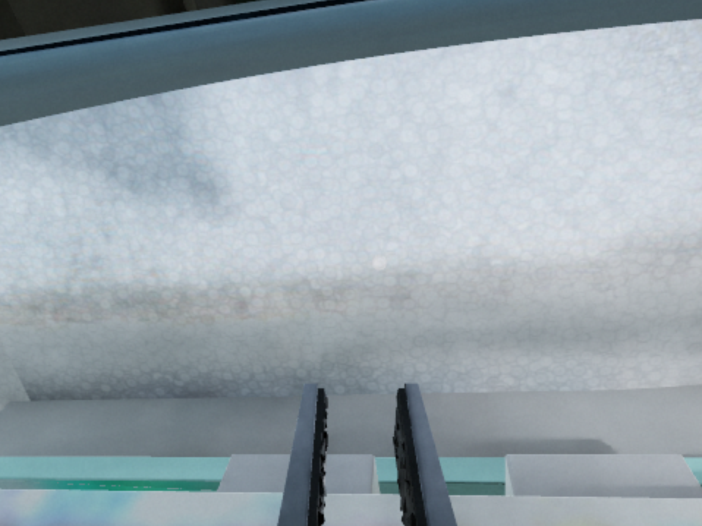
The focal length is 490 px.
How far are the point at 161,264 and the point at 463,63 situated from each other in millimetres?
180

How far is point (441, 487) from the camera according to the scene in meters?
0.12

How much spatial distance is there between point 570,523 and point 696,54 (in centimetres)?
17.7

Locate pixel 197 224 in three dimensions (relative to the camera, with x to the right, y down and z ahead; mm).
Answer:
(-79, -20, 249)

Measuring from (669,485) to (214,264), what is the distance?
217 millimetres

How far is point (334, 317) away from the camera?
10.33 inches

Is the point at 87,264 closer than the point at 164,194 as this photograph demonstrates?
No

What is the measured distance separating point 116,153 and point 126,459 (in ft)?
0.51

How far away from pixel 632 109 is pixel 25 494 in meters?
0.29

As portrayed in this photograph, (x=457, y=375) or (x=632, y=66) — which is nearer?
(x=632, y=66)

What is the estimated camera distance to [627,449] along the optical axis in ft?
0.76

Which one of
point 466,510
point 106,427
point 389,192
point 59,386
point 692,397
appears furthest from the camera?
point 59,386

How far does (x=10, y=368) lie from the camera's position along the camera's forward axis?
30.8 centimetres

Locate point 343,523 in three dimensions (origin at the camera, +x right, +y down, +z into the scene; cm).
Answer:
(-0.3, 9.0, 17.5)

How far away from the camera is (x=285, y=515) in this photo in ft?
0.36

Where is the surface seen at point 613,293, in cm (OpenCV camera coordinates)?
(12.7, 1.4, 23.9)

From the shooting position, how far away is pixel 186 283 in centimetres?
26.3

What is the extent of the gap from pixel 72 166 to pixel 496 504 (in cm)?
24.2

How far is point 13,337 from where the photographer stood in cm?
29.6

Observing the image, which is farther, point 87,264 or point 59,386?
point 59,386

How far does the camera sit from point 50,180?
24.7 cm

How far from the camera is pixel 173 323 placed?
0.28 metres

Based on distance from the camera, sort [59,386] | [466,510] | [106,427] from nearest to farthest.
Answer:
1. [466,510]
2. [106,427]
3. [59,386]
